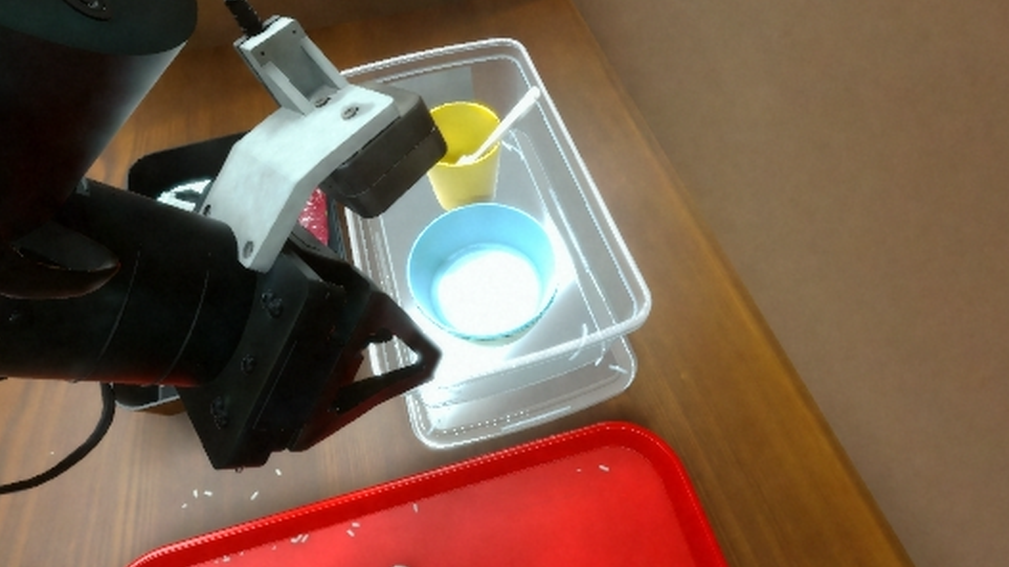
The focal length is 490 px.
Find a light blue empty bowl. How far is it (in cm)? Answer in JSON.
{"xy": [470, 271], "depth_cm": 43.6}
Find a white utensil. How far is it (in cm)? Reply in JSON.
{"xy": [521, 112], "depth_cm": 38.1}
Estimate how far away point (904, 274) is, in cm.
29.8
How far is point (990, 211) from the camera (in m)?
0.246
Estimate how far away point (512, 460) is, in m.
0.365
